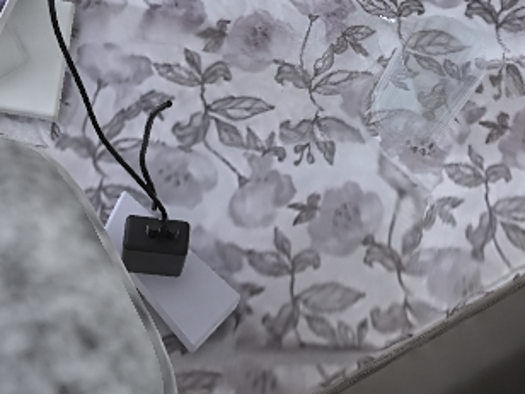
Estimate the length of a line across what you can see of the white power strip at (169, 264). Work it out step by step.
Real size ~ 14.0 cm
Edge pixels: (117, 199), (218, 325)
Size in the image = sqrt((218 - 117)**2 + (325 - 199)**2) = 161 px
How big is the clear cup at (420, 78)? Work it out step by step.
Real size ~ 9.7 cm
Edge pixels: (380, 78), (483, 78)
Size in the image = 483 - 380 = 103 px
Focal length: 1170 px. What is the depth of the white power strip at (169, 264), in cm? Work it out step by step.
Distance = focal length * real size / size in the image = 1170 * 14.0 / 161 = 101.7 cm
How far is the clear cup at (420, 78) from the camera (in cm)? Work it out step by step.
Distance = focal length * real size / size in the image = 1170 * 9.7 / 103 = 110.2 cm
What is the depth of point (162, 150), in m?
1.063
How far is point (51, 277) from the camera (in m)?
0.564
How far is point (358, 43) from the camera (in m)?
1.142
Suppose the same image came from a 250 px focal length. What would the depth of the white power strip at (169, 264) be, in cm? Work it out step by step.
Distance = focal length * real size / size in the image = 250 * 14.0 / 161 = 21.7 cm
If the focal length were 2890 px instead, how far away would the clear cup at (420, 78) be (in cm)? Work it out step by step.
Distance = focal length * real size / size in the image = 2890 * 9.7 / 103 = 272.2 cm
